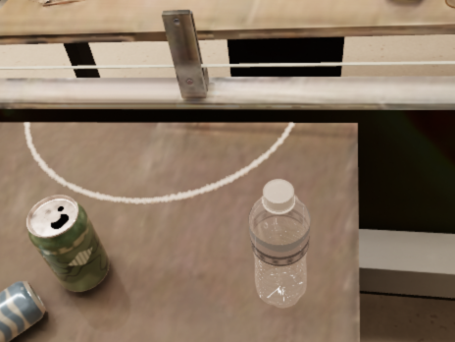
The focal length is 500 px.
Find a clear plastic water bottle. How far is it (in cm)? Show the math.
Location: (281, 273)
Opposite edges: (253, 252), (307, 250)
Apparent size = sqrt((307 - 253)^2 + (252 - 250)^2) = 54 px
Actual size: about 5.6 cm
Depth = focal length * actual size / apparent size = 500 * 5.6 / 54 = 51.9 cm
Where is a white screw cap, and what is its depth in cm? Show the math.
Location: (275, 194)
Opposite edges: (278, 179), (278, 212)
Apparent size = 212 - 179 = 33 px
Actual size: about 3.2 cm
Depth = focal length * actual size / apparent size = 500 * 3.2 / 33 = 48.5 cm
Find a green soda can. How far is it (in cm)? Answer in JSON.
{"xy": [74, 236], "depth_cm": 54.7}
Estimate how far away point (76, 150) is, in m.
0.790
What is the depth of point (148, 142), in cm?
79.0
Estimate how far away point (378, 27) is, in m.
1.094
